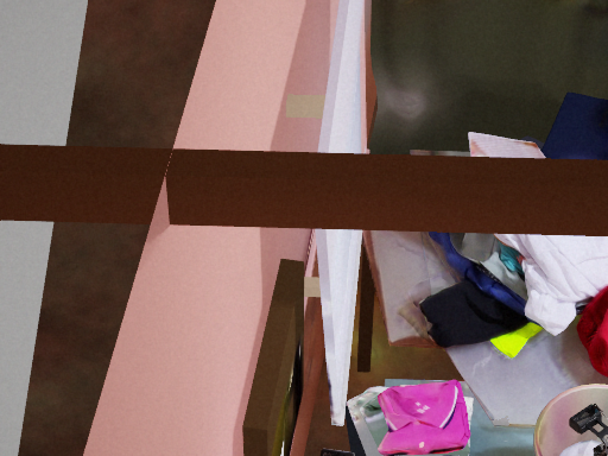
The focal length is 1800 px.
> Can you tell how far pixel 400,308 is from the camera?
4.43 metres
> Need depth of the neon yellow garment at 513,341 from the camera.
4.35 metres
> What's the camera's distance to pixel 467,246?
4.43 metres
